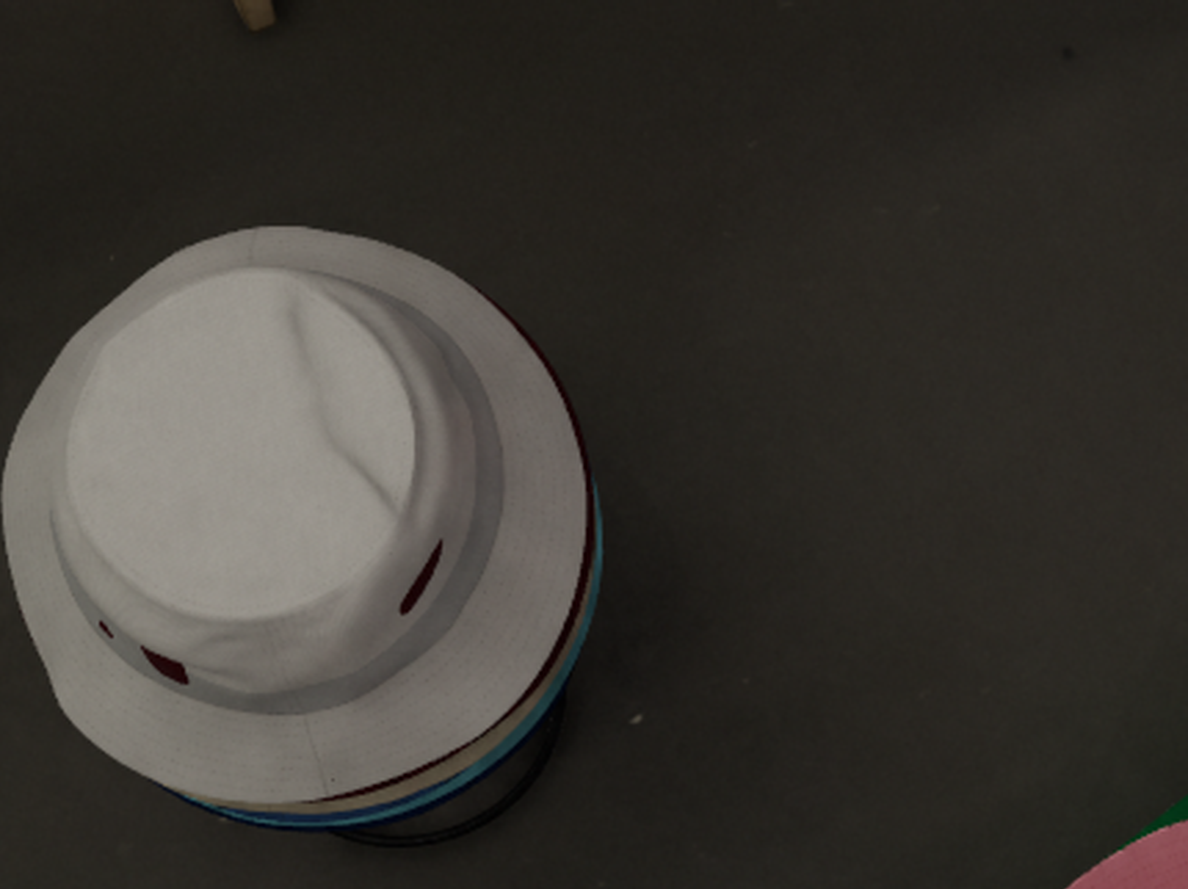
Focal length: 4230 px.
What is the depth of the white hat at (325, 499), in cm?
169.5
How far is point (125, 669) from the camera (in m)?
1.67
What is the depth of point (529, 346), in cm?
171.9
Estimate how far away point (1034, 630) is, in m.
1.93
